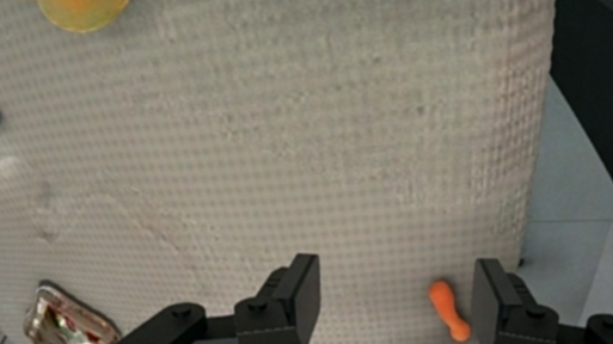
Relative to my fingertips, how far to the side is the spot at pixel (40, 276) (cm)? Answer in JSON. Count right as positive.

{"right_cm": -36.3}

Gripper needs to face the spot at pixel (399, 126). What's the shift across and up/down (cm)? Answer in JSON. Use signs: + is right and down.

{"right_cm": 0.1, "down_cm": -3.9}

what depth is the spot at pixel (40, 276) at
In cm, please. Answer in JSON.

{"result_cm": 40.3}

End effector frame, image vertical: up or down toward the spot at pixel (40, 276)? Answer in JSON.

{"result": "down"}

